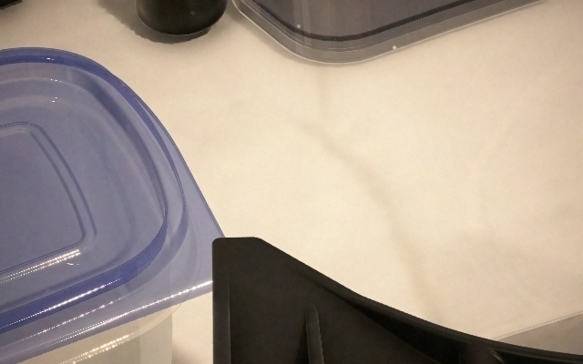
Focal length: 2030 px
does pixel column 200, row 175 sit further than 40 centimetres away from the lens
Answer:
Yes
Compute the depth of pixel column 250, row 26 in camera coordinates. In centimeters, please. Just the number.
Answer:
70.2
what is distance of pixel column 524, row 50 to the camera
In centimeters, please. Just the number.
Answer:
68.4
Is it pixel column 461, row 347 or pixel column 263, row 196 that's closer to the camera?
Answer:
pixel column 461, row 347
Pixel column 334, row 244 is less than 100 centimetres from camera, true?
Answer:
Yes
From this vantage point, how far off is pixel column 461, row 363 (centimeters)? Just the number.
Answer:
47.0
Compute the norm of the vector from pixel column 461, row 363 to pixel column 524, row 50. In centimeters, please. Just the number.
Answer:
23.4
